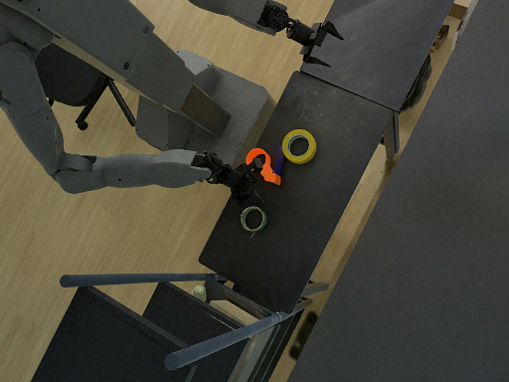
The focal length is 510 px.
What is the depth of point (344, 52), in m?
1.823
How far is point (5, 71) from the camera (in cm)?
123.8
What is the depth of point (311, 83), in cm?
185.1
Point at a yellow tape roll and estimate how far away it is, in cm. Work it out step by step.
Position in the image: (286, 144)
Edges: (287, 134), (311, 158)
Size in pixels = √((311 − 287)² + (158 − 134)²) = 34 px
True size ≈ 12.2 cm
Distance from the camera = focal length × true size ÷ size in pixels = 510 × 12.2 ÷ 34 = 183.0 cm
